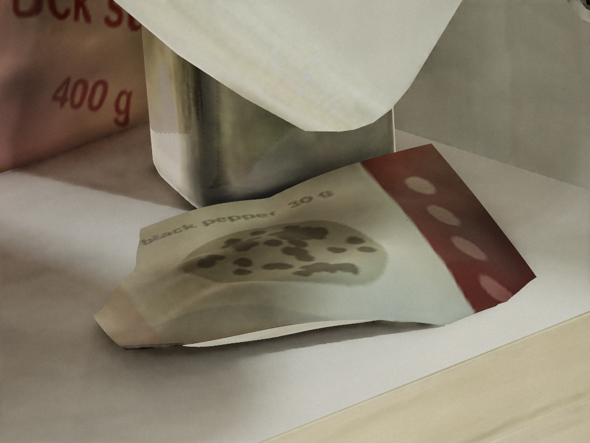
1. What is the distance between the camera and the spot at (342, 12)? Use a full sentence.
The spot at (342, 12) lies at roughly 29.0 cm from the camera.
2. How far away from the viewer does the spot at (352, 331) sit? Use a full sentence.
The spot at (352, 331) appears at a camera distance of 41.3 cm.
3. Estimate the real-world distance between the spot at (352, 331) and the spot at (375, 330). Use a full sentence.
The vector from the spot at (352, 331) to the spot at (375, 330) has a length of 0.4 cm.
4. When you look at this picture and think about how far things are from the camera, which would you say is nearer, the spot at (437, 359) or the spot at (366, 89)? Use a full sentence.
Comparing the spot at (437, 359) with the spot at (366, 89), the nearer to the camera is the spot at (366, 89).
5. How far does the spot at (99, 69) lie from the point of view of this shot? Use a full sentence.
The estimated depth of the spot at (99, 69) from the camera is 52.6 cm.
6. Straight-line distance, the spot at (366, 89) to the spot at (126, 252)? Use a full sentence.
The distance of the spot at (366, 89) from the spot at (126, 252) is about 17.4 cm.
7. How far into the scene is the spot at (375, 330), counting from the camera? Use a full sentence.
The distance from the camera to the spot at (375, 330) comes out to 41.2 cm.
8. What's the depth to the spot at (126, 252)? Use a full sentence.
In this image, the depth of the spot at (126, 252) is roughly 46.3 cm.
